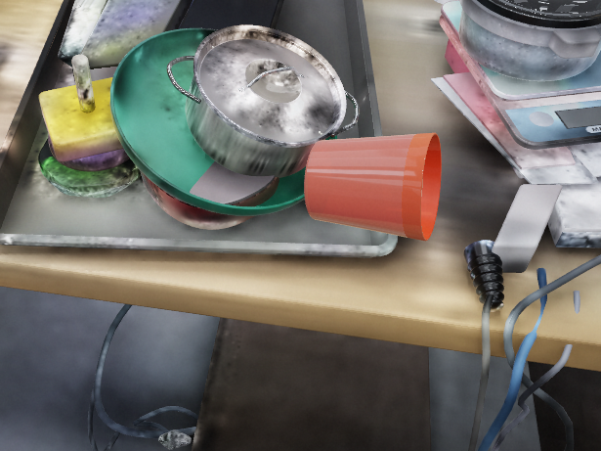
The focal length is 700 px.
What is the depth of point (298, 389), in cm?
116.0
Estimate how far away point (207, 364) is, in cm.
122.6
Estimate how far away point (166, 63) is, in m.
0.585
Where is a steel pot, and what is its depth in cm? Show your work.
Position in the image: (217, 143)
Opposite edges: (174, 86), (294, 173)
Apparent span = sqrt((294 - 174)^2 + (173 - 86)^2) = 148 px
Physical span: about 11.2 cm
Depth = focal length * physical span / apparent span = 700 * 11.2 / 148 = 53.0 cm
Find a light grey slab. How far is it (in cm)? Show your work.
Position in the image: (512, 246)
Opposite edges: (506, 217), (543, 233)
Apparent span = sqrt((543 - 506)^2 + (233 - 217)^2) = 40 px
Physical span: about 2.8 cm
Depth = focal length * physical span / apparent span = 700 * 2.8 / 40 = 49.0 cm
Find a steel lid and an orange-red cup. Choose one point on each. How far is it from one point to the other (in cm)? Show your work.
Steel lid: at (293, 76), depth: about 53.8 cm
Orange-red cup: at (346, 188), depth: about 47.8 cm
Offset across the image: about 9.5 cm
Depth offset = 53.8 - 47.8 = 6.0 cm
Total distance = sqrt(offset across the image^2 + depth offset^2) = sqrt(9.5^2 + 6.0^2) = 11.2 cm
